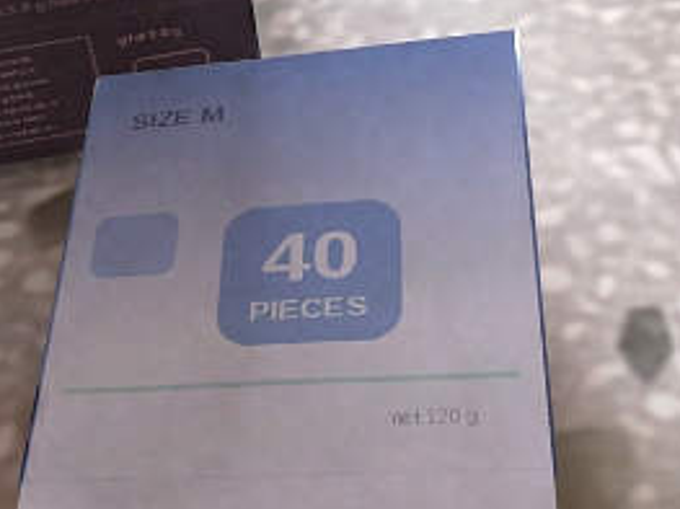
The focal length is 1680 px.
Subtracting the depth of the small blue cardboard box at (233, 391) from that of the spot at pixel (283, 83) gives 6.5 cm.
The depth offset of the spot at pixel (658, 290) relative to the spot at pixel (464, 334) is 8.3 cm.
The distance from the camera to the spot at pixel (614, 378) is 44.0 cm.
The distance from the camera to the spot at pixel (510, 363) is 37.0 cm.
Relative to the camera, the spot at pixel (102, 244) sits at a depth of 40.6 cm.
The range from the camera to the spot at pixel (19, 52) is 48.1 cm.
